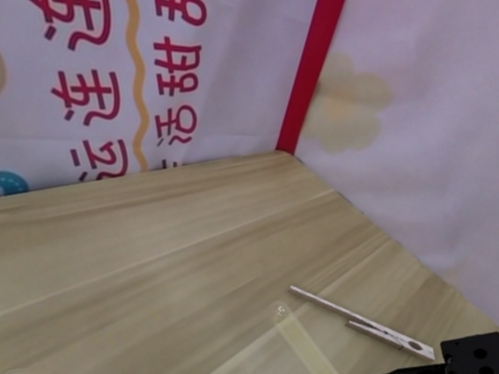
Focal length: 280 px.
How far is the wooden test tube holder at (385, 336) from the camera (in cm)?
31.7
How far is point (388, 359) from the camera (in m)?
0.310
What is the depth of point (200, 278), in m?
0.315
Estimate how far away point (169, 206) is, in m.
0.384
